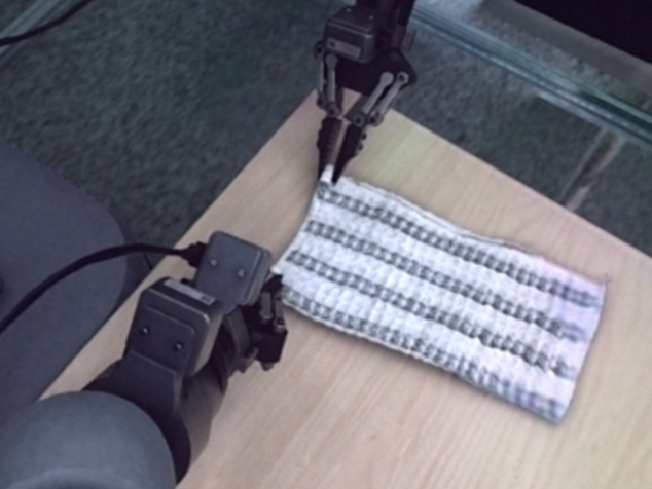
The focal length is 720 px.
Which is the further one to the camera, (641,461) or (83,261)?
(641,461)

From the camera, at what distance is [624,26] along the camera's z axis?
5.007ft

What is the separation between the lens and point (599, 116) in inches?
59.17

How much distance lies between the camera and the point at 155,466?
338 millimetres

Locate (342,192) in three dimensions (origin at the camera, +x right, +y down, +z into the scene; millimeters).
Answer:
(16, -48, 670)

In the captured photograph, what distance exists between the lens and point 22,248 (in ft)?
3.429

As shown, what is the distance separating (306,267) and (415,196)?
13.1cm

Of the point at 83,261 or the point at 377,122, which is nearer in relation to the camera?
the point at 83,261

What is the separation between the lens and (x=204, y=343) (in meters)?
0.381

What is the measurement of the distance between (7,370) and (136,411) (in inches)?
27.73

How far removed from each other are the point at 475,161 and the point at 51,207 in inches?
26.55

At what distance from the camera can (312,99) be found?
0.733 m

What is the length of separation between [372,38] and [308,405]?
0.300 metres

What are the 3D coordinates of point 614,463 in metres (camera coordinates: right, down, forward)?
(0.232, 0.176, 0.587)

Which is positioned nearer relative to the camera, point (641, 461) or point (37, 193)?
point (641, 461)

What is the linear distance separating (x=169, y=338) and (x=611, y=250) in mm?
455

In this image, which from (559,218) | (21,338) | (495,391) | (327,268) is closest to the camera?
(495,391)

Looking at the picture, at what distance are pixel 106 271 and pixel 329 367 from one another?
21.57 inches

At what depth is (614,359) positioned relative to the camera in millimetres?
626

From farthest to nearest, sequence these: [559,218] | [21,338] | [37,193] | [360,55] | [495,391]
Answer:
[37,193]
[21,338]
[559,218]
[495,391]
[360,55]

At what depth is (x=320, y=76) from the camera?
0.631 meters

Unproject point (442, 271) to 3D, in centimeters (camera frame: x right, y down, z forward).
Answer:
(10.4, 2.4, 64.8)

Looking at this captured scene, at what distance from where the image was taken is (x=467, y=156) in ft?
2.329
